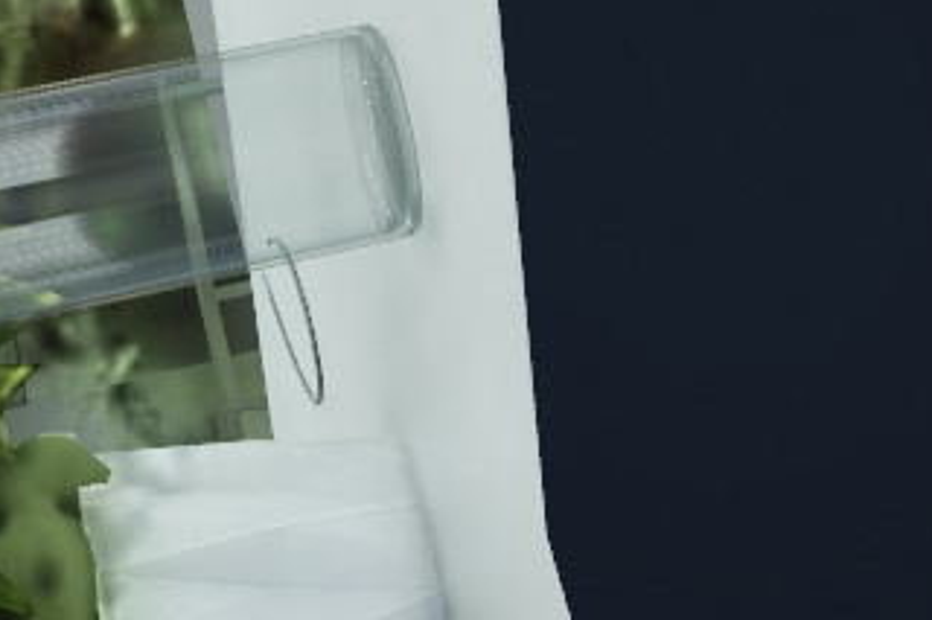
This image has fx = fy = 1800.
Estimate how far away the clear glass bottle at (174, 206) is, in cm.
49.6
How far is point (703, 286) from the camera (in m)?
0.157
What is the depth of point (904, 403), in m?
0.109
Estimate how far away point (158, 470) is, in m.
0.689
